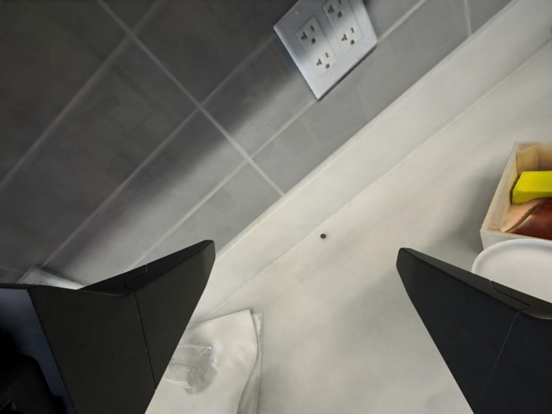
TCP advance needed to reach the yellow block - 17.9 cm
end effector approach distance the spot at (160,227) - 26.3 cm
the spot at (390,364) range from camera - 27.9 cm
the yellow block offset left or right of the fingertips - 27.4 cm to the right
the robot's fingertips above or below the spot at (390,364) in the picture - above
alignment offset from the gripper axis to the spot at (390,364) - 11.7 cm to the right; 21.1 cm down
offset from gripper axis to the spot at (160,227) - 23.4 cm to the left; 10.6 cm down
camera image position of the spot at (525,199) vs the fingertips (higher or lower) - higher
